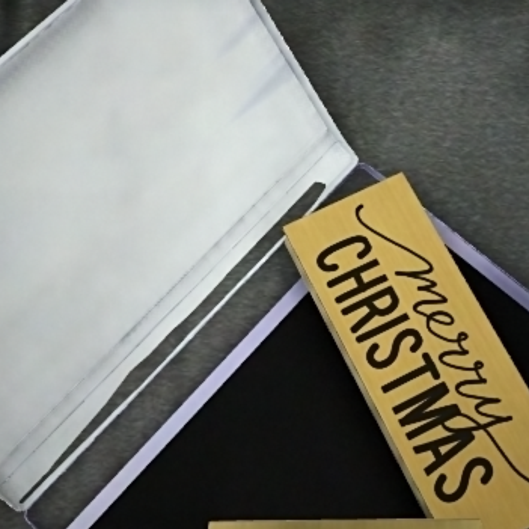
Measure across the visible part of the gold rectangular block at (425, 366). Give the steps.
True span ≈ 5.3 cm
Opposite edges: (366, 400), (492, 328)
Span in pixels = √((492 - 366)² + (400 - 328)²) = 145 px
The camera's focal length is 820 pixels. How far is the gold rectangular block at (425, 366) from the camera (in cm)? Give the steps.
Distance = focal length · true span / span in pixels = 820 · 5.3 / 145 = 30.0 cm
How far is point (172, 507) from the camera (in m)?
0.29
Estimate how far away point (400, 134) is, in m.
0.35
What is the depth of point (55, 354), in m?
0.30
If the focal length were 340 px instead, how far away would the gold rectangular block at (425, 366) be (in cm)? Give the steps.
Distance = focal length · true span / span in pixels = 340 · 5.3 / 145 = 12.4 cm
